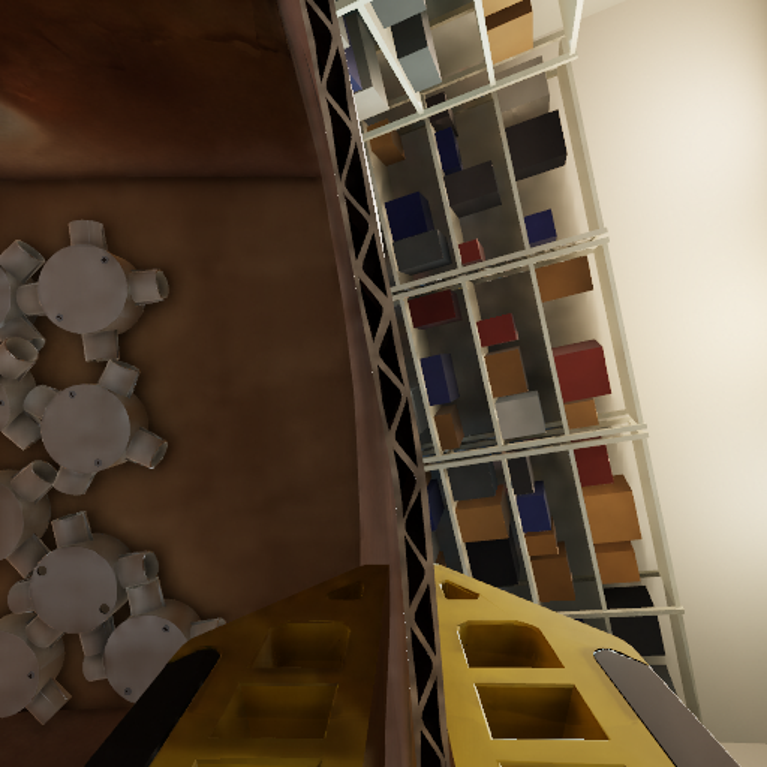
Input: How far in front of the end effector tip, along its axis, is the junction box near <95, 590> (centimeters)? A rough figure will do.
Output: approx. 18 centimeters
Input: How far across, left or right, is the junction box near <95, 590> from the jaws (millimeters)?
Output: left by 209 millimeters
